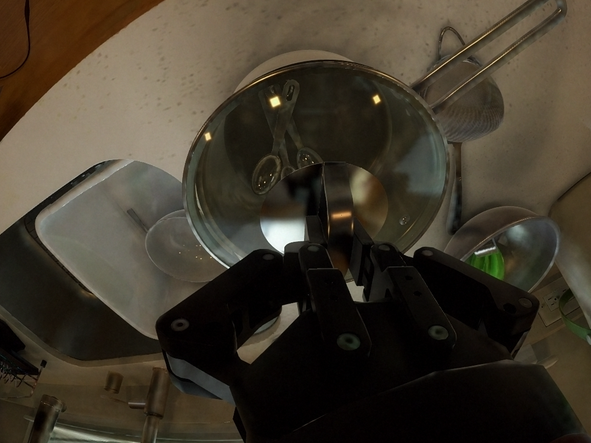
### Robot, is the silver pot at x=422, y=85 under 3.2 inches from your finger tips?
No

